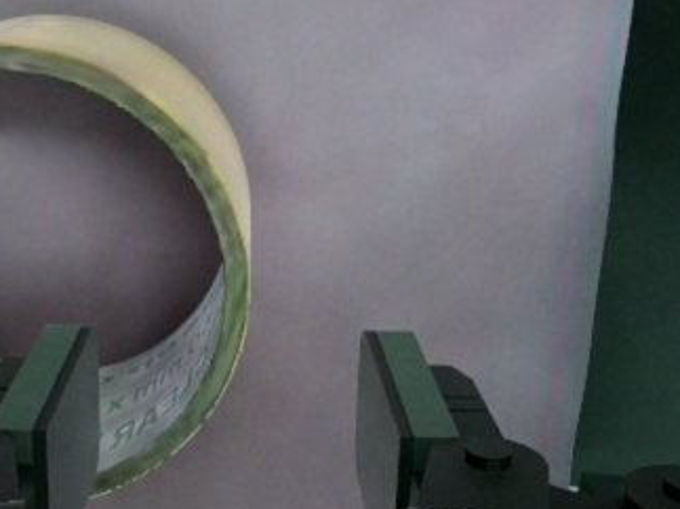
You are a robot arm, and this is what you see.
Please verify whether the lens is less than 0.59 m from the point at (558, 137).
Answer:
Yes
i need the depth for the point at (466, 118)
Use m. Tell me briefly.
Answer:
Roughly 0.255 m.
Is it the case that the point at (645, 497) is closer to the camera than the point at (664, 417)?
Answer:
Yes
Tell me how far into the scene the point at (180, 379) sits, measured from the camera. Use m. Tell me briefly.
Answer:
About 0.227 m.
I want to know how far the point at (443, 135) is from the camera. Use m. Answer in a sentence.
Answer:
That's 0.256 m.
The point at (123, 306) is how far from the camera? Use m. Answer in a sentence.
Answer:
I'd estimate 0.261 m.
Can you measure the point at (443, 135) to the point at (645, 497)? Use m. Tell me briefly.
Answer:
About 0.153 m apart.
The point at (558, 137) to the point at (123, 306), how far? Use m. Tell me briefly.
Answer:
Somewhere around 0.106 m.
